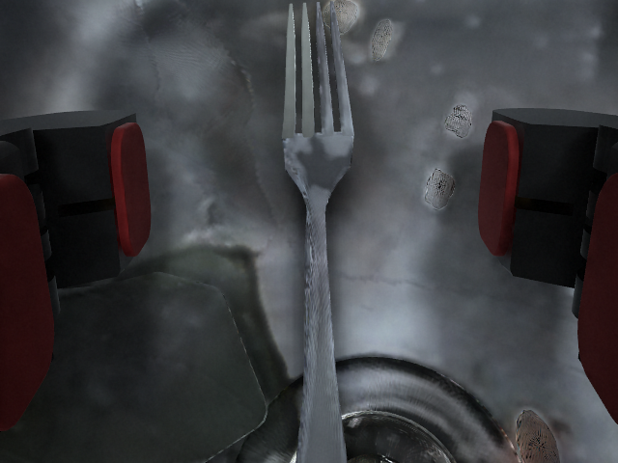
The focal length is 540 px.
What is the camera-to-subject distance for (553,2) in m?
0.220

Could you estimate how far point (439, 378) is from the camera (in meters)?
0.180

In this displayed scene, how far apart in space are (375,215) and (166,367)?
3.52 inches

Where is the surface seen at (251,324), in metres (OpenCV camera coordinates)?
(-0.020, 0.032, 0.187)

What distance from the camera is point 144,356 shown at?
0.179m

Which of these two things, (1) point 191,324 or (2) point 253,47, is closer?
(1) point 191,324

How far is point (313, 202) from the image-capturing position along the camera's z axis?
0.192m

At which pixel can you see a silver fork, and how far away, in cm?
[321,415], 17.1 cm

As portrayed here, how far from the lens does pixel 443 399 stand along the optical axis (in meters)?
0.178

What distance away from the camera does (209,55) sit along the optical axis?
22.7cm

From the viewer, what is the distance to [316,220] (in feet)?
0.618

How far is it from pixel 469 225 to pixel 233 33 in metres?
0.126

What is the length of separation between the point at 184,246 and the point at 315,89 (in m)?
0.082

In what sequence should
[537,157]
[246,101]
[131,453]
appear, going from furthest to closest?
[246,101], [131,453], [537,157]

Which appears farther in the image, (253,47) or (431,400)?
(253,47)

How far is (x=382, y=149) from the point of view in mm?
208

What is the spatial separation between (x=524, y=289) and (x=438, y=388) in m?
0.045

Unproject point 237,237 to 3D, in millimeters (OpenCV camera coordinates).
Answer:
(-26, 2, 198)
